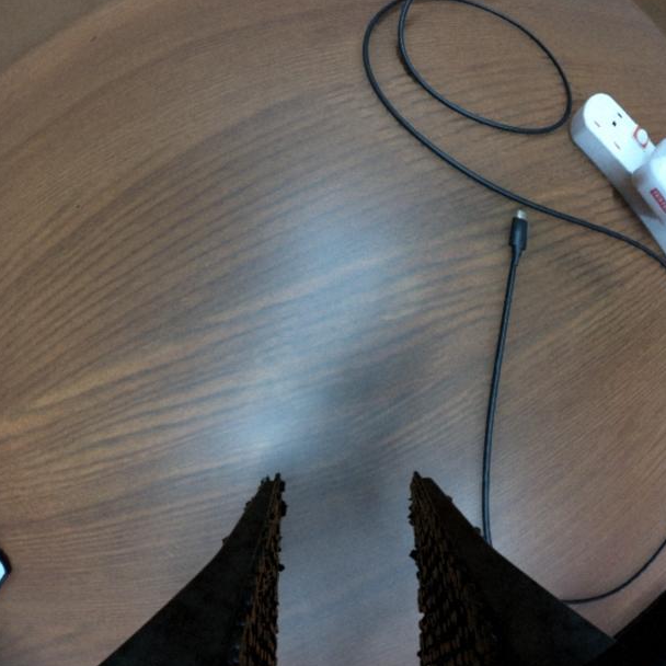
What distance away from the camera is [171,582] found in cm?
17.0

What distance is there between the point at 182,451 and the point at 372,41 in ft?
1.001

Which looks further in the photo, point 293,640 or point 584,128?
point 584,128

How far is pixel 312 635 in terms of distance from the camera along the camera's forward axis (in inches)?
6.69

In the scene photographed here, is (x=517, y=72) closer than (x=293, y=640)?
No

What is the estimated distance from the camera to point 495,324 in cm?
19.2

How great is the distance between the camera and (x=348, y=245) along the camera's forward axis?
0.633 feet

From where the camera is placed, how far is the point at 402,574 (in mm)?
176

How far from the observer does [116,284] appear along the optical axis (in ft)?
0.612

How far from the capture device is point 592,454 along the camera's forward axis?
18.6 cm

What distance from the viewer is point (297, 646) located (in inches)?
6.63

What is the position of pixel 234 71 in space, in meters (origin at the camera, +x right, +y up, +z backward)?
(-0.068, 0.183, -0.204)

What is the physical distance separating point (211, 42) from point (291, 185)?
0.156 meters

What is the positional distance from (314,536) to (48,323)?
206mm

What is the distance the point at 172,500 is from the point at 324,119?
243mm

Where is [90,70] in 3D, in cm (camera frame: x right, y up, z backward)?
(-20.4, 22.1, -20.3)

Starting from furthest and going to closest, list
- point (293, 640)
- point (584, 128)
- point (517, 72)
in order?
1. point (517, 72)
2. point (584, 128)
3. point (293, 640)
